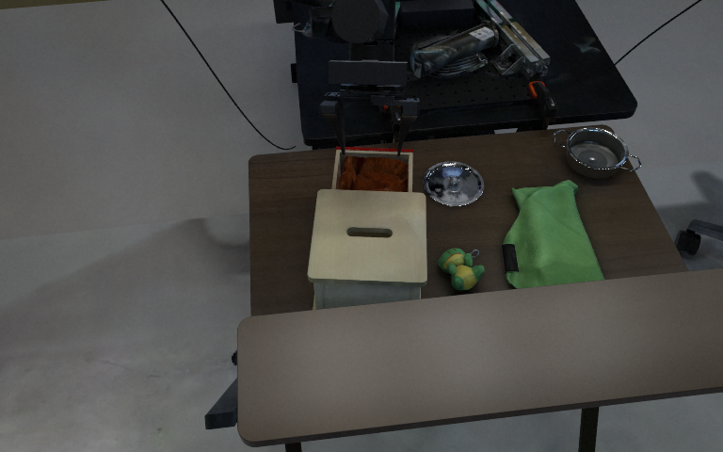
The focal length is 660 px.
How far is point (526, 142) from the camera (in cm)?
112.1
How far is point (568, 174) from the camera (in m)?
1.073
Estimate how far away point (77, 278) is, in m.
1.822
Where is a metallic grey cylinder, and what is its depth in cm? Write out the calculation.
Position in the image: (439, 51)
Edge pixels: (412, 69), (498, 39)
Apparent size = sqrt((498 - 412)**2 + (69 - 39)**2) = 91 px
Real size ~ 17.6 cm
Depth = focal length * real size / apparent size = 660 * 17.6 / 91 = 127.6 cm
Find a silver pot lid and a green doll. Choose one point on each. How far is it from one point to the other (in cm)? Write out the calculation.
Silver pot lid: pixel (453, 188), depth ~ 104.9 cm
Green doll: pixel (465, 281), depth ~ 91.3 cm
Offset in the image plane ~ 13.5 cm
Depth offset = 104.9 - 91.3 = 13.6 cm
Straight-line distance = sqrt(offset in the image plane**2 + depth offset**2) = sqrt(13.5**2 + 13.6**2) = 19.2 cm
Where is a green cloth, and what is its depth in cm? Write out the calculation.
Position in the image: (539, 258)
Edge pixels: (503, 241), (585, 229)
Apparent size = sqrt((585 - 503)**2 + (241 - 229)**2) = 83 px
Real size ~ 12.4 cm
Depth = focal length * real size / apparent size = 660 * 12.4 / 83 = 98.6 cm
